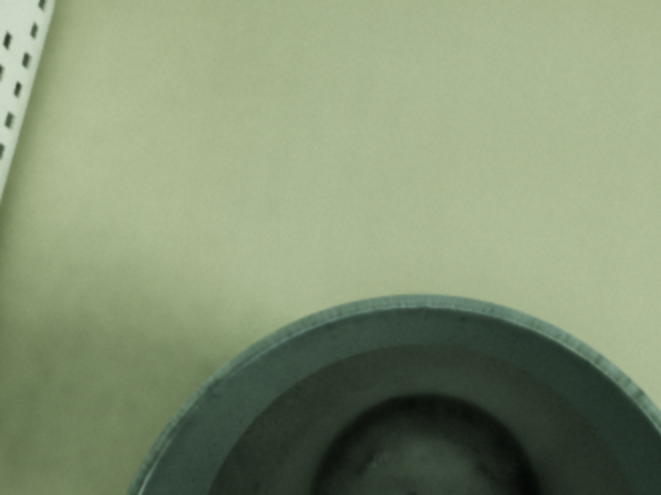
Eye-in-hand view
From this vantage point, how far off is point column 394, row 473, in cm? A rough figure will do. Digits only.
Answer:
14
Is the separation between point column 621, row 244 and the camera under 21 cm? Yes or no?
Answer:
yes
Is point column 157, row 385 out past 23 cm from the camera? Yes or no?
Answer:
no
